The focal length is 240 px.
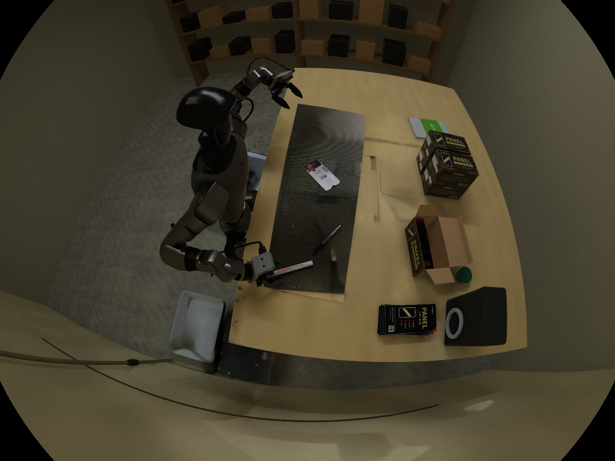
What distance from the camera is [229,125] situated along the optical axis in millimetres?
508

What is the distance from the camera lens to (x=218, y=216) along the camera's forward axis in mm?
557

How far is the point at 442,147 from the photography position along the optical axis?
0.73m

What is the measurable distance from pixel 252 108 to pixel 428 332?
1.02 metres

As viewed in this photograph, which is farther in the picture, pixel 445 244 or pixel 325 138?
pixel 325 138

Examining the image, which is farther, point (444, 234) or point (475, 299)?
point (444, 234)

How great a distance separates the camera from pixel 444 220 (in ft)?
2.29

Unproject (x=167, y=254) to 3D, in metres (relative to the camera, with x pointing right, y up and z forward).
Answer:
(-0.380, -0.066, 0.564)

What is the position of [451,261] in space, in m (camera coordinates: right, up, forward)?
(0.448, -0.096, 0.637)

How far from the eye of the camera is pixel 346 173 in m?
0.90

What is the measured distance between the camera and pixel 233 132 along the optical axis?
2.064 feet

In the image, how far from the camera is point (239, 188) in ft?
2.10

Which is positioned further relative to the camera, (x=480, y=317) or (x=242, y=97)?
(x=242, y=97)

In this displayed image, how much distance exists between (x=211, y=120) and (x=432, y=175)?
2.454 ft

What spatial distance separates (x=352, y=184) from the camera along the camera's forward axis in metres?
0.87

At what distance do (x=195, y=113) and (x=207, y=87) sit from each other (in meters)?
0.07

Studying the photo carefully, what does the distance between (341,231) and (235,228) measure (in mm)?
401
